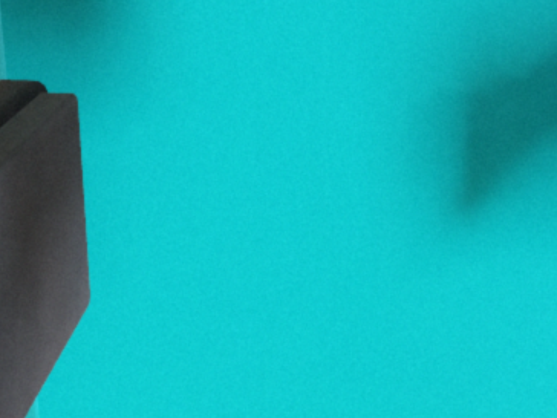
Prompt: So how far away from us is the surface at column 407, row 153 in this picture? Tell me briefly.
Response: Somewhere near 0.197 metres.

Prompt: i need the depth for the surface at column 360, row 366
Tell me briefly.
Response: 0.204 metres or so.

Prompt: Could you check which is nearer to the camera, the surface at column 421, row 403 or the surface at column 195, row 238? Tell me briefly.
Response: The surface at column 195, row 238, it seems.

